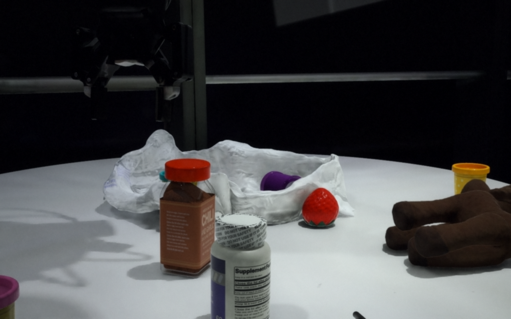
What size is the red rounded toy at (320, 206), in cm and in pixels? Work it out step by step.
Real size ≈ 4.8 cm
Endpoints: (320, 187), (320, 226)
Size in pixels = 226 - 187 = 39 px
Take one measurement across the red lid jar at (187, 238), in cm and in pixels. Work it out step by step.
Real size ≈ 9.1 cm
Endpoints: (187, 182), (187, 276)
Size in pixels = 276 - 182 = 94 px
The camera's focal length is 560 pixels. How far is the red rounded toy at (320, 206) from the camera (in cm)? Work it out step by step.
Distance = focal length * real size / size in pixels = 560 * 4.8 / 39 = 68.9 cm
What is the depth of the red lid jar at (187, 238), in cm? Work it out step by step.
Distance = focal length * real size / size in pixels = 560 * 9.1 / 94 = 54.2 cm
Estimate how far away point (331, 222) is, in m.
0.697
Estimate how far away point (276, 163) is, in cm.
86.7
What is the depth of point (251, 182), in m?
0.865
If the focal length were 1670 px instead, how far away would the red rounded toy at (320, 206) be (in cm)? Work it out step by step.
Distance = focal length * real size / size in pixels = 1670 * 4.8 / 39 = 205.5 cm
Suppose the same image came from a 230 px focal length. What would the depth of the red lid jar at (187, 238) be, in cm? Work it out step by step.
Distance = focal length * real size / size in pixels = 230 * 9.1 / 94 = 22.3 cm
